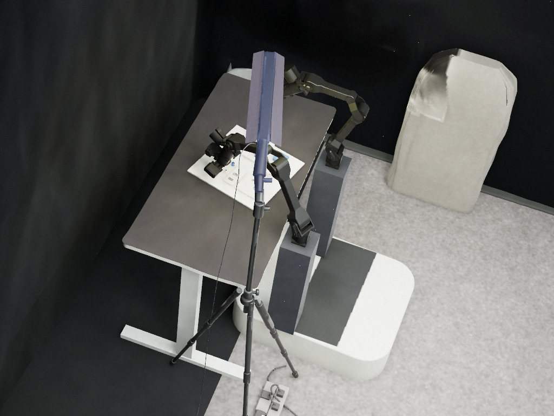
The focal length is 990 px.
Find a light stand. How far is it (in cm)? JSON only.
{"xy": [274, 110], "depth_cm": 371.7}
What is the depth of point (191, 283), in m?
4.227
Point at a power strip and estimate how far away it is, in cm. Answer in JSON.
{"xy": [283, 391], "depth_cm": 456.2}
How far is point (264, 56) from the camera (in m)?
3.766
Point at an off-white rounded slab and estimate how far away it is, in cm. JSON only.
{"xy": [428, 153], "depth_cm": 527.8}
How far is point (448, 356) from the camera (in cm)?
486.4
